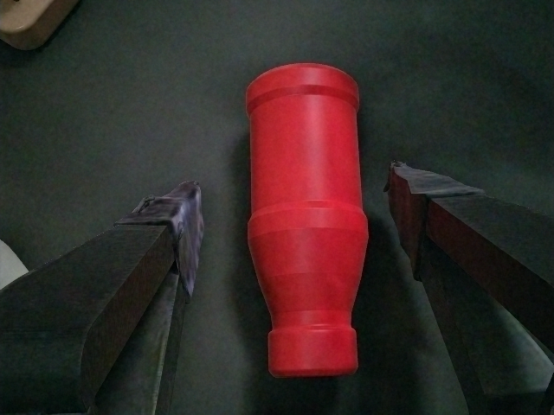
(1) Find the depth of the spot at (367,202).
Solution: About 16.2cm
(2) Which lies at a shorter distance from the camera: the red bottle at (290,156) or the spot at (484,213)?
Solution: The spot at (484,213)
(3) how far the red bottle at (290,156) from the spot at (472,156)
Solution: About 6.0cm
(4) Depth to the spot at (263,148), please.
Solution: About 14.1cm
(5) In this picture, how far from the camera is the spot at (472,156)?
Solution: About 16.4cm
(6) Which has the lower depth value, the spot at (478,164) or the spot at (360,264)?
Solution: The spot at (360,264)
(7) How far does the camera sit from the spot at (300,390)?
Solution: About 15.0cm
